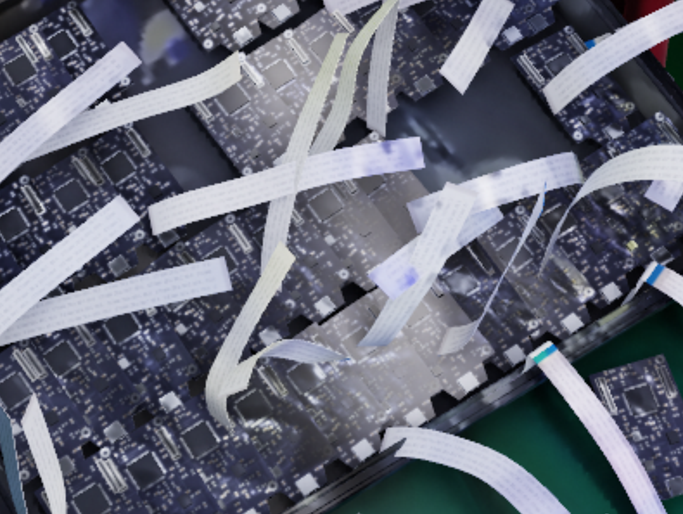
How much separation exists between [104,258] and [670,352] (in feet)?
0.958

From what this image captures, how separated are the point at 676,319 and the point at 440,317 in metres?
0.127

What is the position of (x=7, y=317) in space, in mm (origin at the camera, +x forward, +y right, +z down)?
(723, -156, 28)

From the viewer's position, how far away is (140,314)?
2.514 ft

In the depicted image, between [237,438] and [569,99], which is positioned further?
[569,99]

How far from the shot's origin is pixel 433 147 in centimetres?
82.9

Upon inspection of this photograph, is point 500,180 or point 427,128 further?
point 427,128

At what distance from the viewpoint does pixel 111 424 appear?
2.426 feet

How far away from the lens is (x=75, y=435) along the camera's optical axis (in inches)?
29.08

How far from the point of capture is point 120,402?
2.447 ft

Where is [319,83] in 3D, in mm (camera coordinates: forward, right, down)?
(759, -11, -84)

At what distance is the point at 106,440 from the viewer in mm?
740

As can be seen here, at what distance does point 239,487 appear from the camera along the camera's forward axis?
73.1cm

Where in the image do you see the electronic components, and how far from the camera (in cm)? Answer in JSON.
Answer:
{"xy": [472, 260], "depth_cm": 78.8}

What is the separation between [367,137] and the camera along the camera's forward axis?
0.812m

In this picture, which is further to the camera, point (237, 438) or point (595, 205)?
point (595, 205)

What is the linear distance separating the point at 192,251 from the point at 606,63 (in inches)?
9.17

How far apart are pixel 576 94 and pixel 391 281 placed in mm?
180
